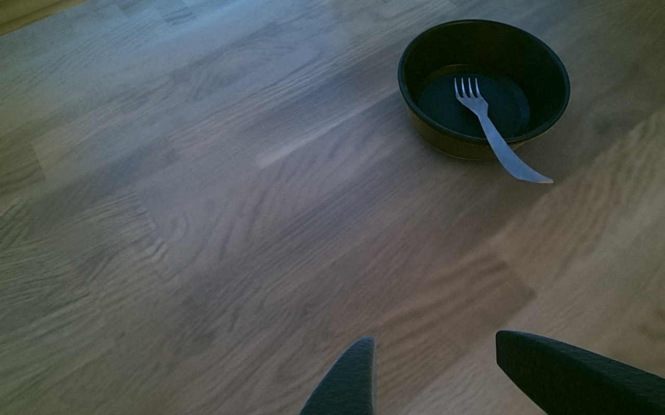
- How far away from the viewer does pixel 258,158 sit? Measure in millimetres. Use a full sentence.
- Looking through the camera, pixel 258,158 is about 329 millimetres away.
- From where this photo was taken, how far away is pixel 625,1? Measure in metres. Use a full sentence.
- The estimated depth of pixel 625,1 from the camera is 0.405 metres.
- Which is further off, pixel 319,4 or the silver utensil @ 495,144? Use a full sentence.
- As for pixel 319,4 and the silver utensil @ 495,144, the farther away is pixel 319,4.
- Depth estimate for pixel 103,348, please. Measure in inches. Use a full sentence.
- Seen from the camera, pixel 103,348 lies at a depth of 10.4 inches.
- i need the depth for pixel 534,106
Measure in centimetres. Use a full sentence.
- From where the picture was taken, pixel 534,106 is about 32.7 centimetres away.
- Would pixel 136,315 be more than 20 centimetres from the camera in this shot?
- yes
